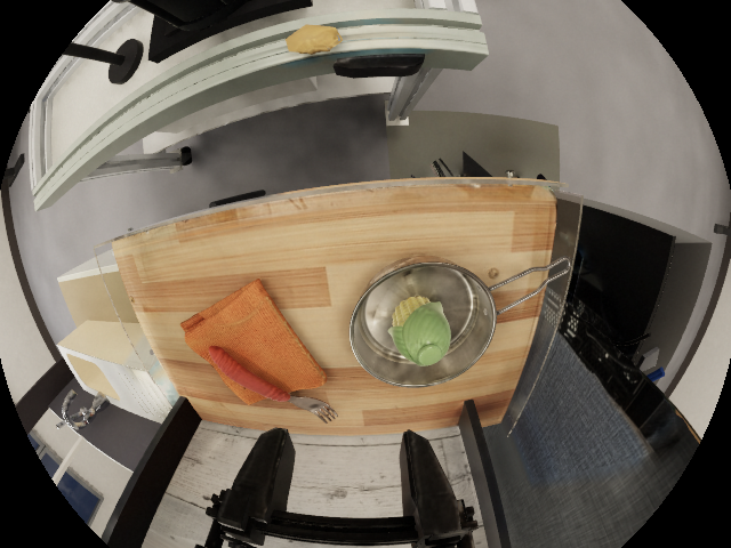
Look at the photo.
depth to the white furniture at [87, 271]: 10.2in
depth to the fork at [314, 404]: 8.7in
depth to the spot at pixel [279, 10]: 4.2in
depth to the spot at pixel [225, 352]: 7.3in
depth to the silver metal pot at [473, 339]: 6.8in
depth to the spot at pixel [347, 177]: 24.6in
